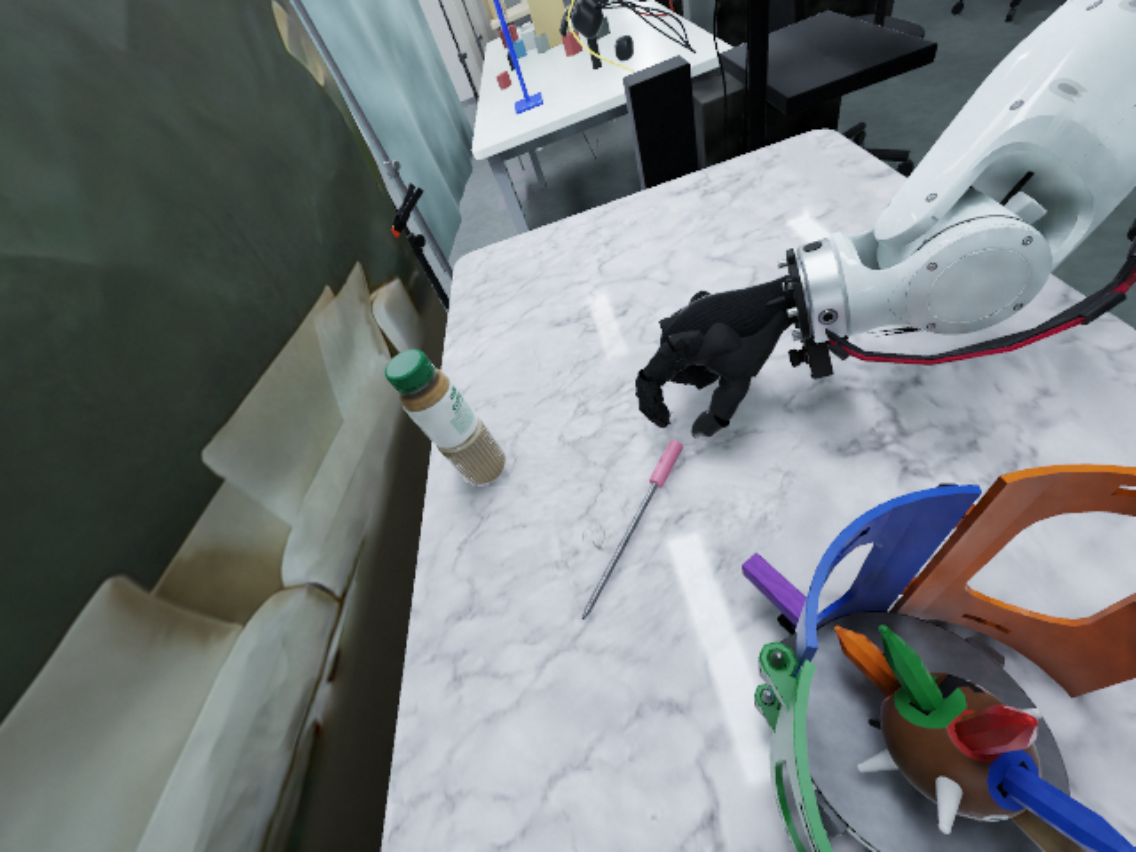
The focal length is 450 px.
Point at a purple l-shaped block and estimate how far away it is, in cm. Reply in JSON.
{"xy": [794, 597], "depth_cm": 29.3}
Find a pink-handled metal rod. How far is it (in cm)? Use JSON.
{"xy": [655, 476], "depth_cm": 42.9}
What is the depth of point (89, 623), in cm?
36.0
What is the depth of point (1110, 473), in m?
0.171
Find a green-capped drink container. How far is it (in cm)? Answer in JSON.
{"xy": [435, 394], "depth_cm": 40.4}
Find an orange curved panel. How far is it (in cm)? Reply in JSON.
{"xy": [1001, 515], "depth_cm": 20.1}
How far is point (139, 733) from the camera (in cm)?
38.1
